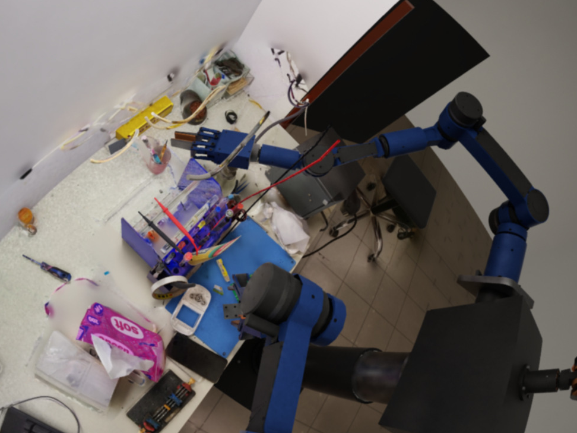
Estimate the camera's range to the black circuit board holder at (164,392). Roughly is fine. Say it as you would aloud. fifty-nine centimetres
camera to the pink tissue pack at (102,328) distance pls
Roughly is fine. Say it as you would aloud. fifty-one centimetres
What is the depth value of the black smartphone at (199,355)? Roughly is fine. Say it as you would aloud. sixty-seven centimetres
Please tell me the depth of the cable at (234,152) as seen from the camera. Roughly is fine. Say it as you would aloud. fifty-four centimetres
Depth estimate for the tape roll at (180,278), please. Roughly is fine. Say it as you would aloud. sixty-two centimetres
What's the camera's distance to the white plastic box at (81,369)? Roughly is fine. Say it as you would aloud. fifty centimetres
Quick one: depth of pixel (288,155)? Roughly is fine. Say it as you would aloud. sixty-eight centimetres
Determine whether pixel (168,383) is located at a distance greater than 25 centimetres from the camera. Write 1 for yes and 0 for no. 1
